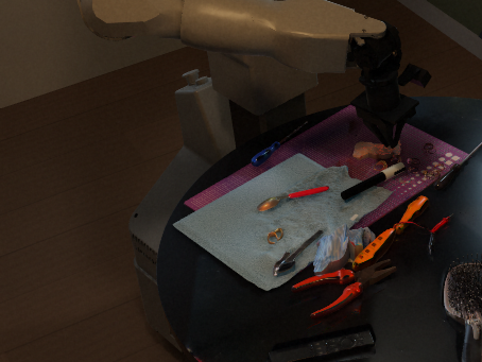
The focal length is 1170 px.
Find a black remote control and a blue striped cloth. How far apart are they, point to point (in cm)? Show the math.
Black remote control: at (288, 354), depth ≈ 180.2 cm
Blue striped cloth: at (338, 244), depth ≈ 196.1 cm
Difference across the image ≈ 17.8 cm
Depth difference = 196.1 - 180.2 = 15.9 cm
Distance = √(difference across the image² + depth difference²) = √(17.8² + 15.9²) = 23.9 cm
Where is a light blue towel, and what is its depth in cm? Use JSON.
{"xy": [230, 236], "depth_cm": 204.4}
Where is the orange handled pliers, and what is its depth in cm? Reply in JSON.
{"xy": [341, 276], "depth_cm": 192.6}
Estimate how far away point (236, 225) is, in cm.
206.6
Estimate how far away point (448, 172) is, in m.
2.136
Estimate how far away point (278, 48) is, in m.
1.921
